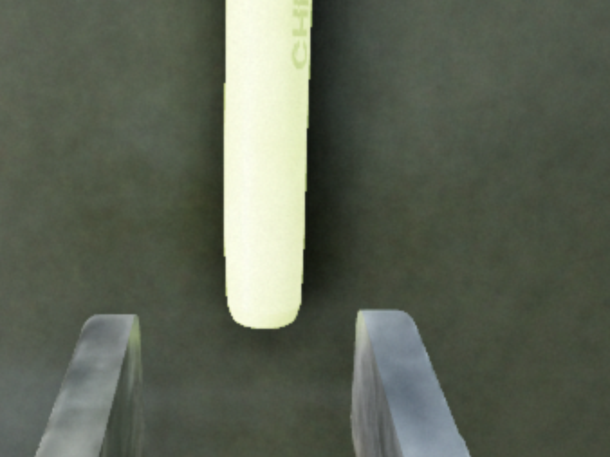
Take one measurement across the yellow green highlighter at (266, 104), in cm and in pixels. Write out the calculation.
True span ≈ 1.3 cm
Edge pixels: (225, 103), (308, 105)
Span in pixels = √((308 − 225)² + (105 − 103)²) = 83 px
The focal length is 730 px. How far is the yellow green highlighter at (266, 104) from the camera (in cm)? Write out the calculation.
Distance = focal length × true span / span in pixels = 730 × 1.3 / 83 = 11.4 cm
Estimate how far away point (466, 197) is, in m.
0.13
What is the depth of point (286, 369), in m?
0.14
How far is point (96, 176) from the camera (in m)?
0.13
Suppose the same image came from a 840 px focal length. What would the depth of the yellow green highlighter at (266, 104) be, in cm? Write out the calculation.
Distance = focal length × true span / span in pixels = 840 × 1.3 / 83 = 13.2 cm
